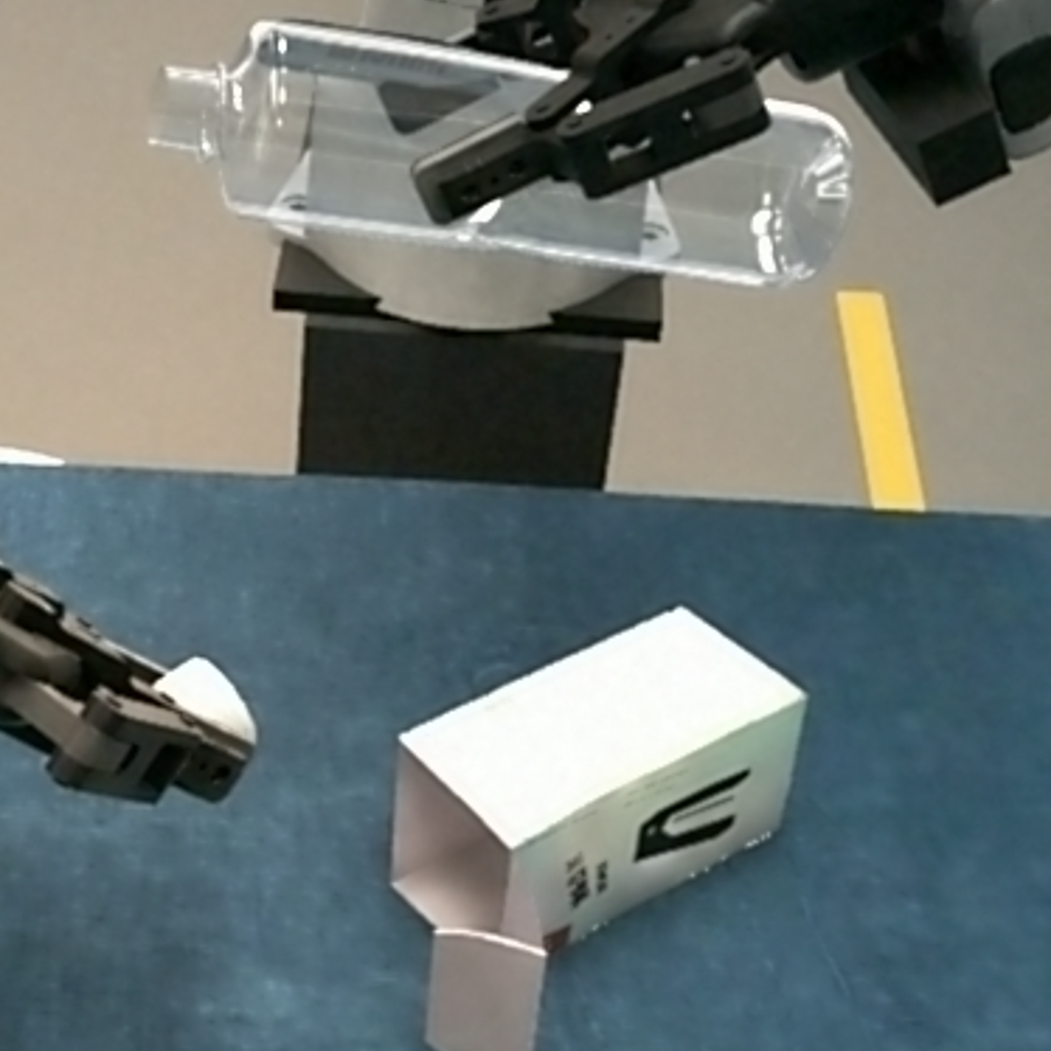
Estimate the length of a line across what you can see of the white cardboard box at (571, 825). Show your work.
True span ≈ 9.3 cm
Edge pixels: (452, 711), (648, 898)
Span in pixels = √((648 - 452)² + (898 - 711)²) = 271 px
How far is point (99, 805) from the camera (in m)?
0.888
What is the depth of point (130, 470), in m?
1.041
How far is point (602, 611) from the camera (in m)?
0.975
